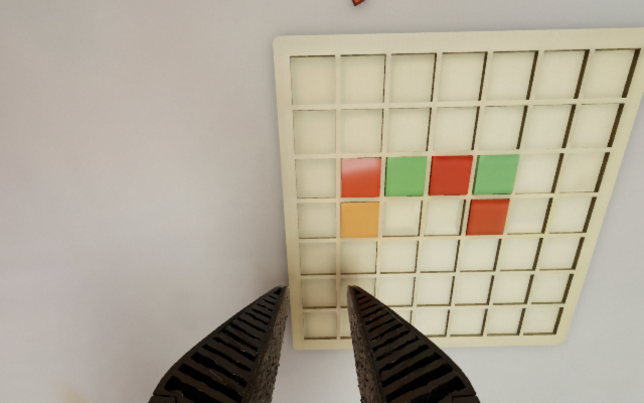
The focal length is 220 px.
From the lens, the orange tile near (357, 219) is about 15 centimeters away.
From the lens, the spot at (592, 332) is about 18 centimeters away.
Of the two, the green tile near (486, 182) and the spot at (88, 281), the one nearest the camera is the green tile near (486, 182).
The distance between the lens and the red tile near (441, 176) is 14 centimeters.
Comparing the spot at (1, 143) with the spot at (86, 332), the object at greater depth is the spot at (86, 332).
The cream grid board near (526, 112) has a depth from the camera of 13 centimeters.
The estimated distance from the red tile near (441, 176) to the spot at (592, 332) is 20 centimeters.
